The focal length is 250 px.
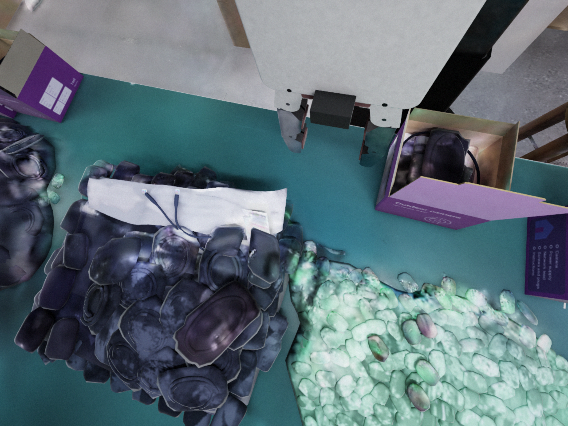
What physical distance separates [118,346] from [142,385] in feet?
0.261

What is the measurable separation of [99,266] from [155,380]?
0.742 feet

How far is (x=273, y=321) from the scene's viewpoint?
50.7cm

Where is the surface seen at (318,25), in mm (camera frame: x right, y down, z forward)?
(24, -132, 174)

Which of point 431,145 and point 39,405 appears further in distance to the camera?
point 39,405

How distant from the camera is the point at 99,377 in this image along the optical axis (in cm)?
47.1

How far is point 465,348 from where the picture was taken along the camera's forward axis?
0.459m

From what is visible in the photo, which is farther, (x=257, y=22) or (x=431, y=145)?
(x=431, y=145)

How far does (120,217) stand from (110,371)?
29.2 cm

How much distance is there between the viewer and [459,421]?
1.371ft

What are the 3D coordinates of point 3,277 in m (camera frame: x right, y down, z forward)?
(-0.728, 0.166, 0.642)

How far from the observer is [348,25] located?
0.169 m

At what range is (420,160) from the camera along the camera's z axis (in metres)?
0.481

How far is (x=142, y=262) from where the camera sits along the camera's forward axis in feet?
1.490

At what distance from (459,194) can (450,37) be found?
0.242m

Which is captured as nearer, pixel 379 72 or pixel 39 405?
pixel 379 72

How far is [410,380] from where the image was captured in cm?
44.4
